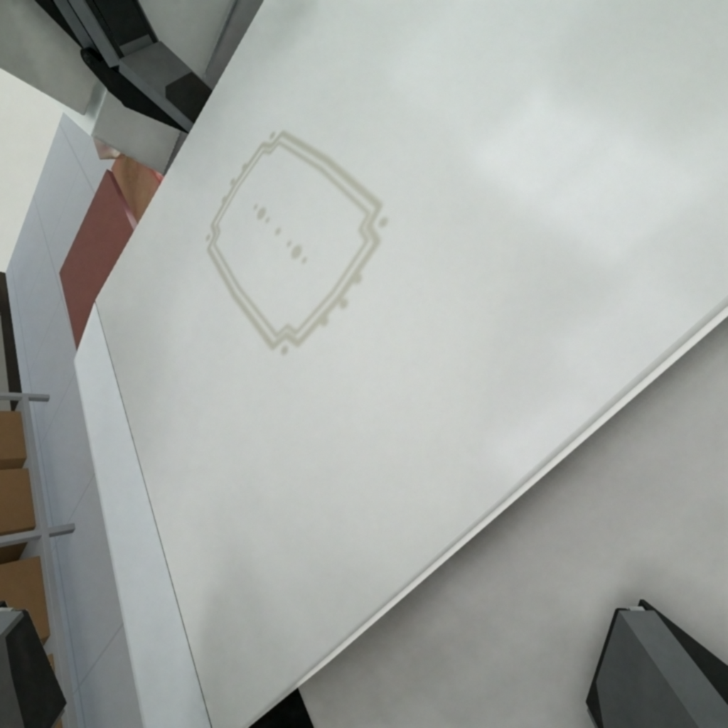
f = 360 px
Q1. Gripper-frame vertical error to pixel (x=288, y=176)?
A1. up: 9.2cm

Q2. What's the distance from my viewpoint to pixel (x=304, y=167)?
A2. 11.3cm

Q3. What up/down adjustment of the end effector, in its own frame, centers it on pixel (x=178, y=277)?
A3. up: 5.8cm

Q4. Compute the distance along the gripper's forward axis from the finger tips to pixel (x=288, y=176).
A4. 6.2cm

